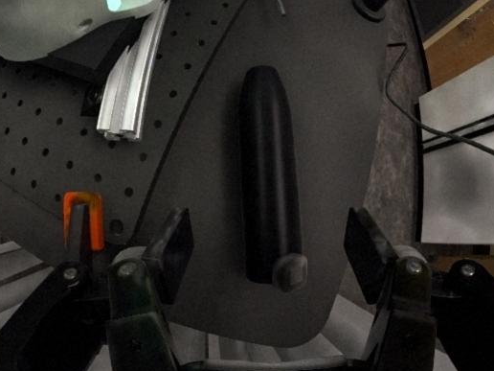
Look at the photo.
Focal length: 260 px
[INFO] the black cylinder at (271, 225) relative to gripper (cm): right 0.3 / down 2.2 / forward 3.0
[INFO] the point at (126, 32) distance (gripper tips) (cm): 14.5
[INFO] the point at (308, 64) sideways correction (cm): right 4.1
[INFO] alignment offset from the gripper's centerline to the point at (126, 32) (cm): left 9.0 / up 9.8
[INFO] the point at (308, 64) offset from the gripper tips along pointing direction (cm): 14.5
